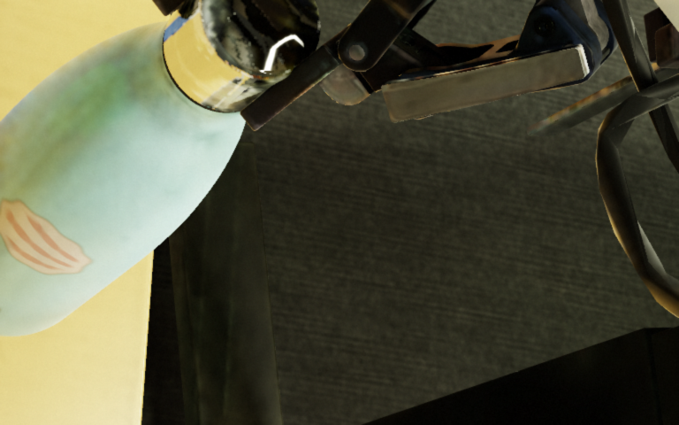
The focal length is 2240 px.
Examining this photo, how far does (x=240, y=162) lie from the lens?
1.743m

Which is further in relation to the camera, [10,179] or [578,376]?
[578,376]

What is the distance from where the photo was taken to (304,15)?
64.0 cm

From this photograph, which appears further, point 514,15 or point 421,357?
point 514,15

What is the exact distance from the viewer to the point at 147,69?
0.668 m

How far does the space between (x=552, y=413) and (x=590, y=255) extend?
0.718 metres

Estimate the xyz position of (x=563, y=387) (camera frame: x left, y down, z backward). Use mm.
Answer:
(-126, 98, -1266)

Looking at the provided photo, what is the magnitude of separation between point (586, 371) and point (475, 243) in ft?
2.256

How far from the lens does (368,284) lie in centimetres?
187.1

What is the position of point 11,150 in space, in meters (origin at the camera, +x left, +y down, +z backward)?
(0.108, -0.020, -0.737)

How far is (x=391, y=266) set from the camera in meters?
1.886

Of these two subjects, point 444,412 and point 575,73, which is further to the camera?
point 444,412

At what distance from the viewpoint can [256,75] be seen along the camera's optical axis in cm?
63.1

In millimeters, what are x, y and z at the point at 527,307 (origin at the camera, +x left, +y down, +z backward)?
(-162, 82, -1939)

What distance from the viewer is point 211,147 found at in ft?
2.248

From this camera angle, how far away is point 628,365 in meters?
1.210

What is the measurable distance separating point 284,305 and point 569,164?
1.060ft

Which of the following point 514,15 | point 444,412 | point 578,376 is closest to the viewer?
point 578,376

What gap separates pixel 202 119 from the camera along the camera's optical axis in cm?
66.6

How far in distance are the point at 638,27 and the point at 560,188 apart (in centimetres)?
18.9

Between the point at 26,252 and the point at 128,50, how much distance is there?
4.19 inches

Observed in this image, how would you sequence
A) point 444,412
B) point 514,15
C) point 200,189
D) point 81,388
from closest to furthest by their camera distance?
1. point 200,189
2. point 81,388
3. point 444,412
4. point 514,15

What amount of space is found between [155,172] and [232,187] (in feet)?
3.427
